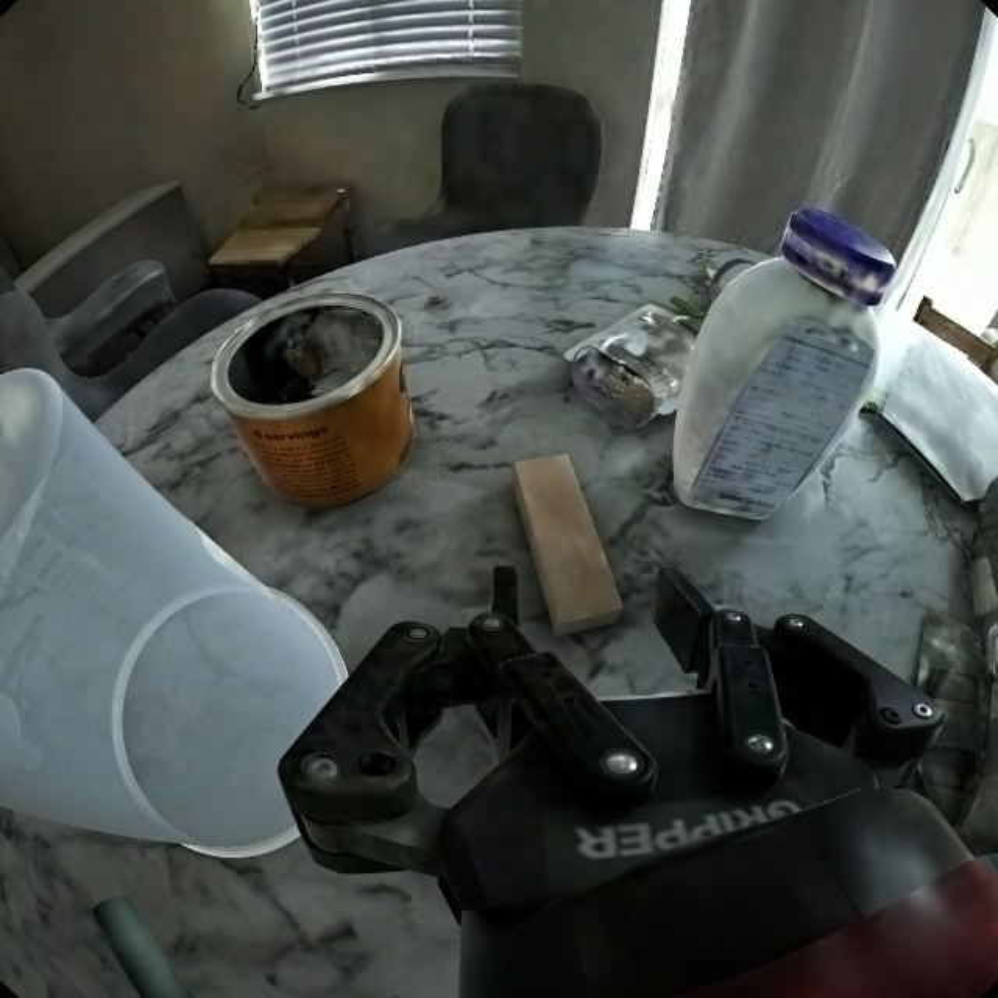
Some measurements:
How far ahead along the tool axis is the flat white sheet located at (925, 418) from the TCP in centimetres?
~8.8 centimeters
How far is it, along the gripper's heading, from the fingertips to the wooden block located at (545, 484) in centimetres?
~4.2 centimeters
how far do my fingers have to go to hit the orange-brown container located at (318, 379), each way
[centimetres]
11.9 centimeters left, 7.3 centimeters up, 7.8 centimeters forward
